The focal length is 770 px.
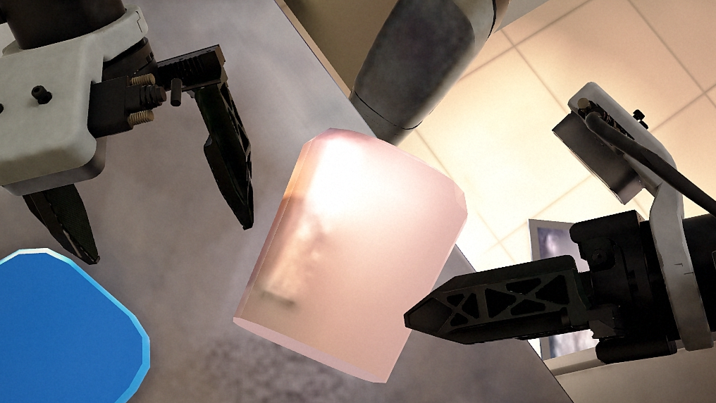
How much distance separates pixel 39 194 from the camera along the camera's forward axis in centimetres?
37.0

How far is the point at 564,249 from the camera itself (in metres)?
1.429

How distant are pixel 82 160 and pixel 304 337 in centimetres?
16.0

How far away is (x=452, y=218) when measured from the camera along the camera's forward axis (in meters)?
0.428

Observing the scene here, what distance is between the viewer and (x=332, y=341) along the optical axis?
40.0cm

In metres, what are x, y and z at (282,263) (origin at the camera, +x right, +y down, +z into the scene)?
(-0.040, 0.033, 0.407)

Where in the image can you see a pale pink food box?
[327, 247]

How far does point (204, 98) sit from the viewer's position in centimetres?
35.0

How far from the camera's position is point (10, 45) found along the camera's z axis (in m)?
0.348

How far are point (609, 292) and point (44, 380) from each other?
311 millimetres

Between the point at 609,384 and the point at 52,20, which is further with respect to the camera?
the point at 609,384

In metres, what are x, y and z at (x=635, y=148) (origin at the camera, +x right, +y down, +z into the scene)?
(0.102, -0.020, 0.283)

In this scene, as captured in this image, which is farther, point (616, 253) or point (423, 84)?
point (423, 84)

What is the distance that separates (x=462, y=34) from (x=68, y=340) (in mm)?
458

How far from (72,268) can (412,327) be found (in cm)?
23.0

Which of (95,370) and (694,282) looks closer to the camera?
(694,282)

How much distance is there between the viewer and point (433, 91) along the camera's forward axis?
78.0cm

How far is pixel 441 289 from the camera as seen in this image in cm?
32.6
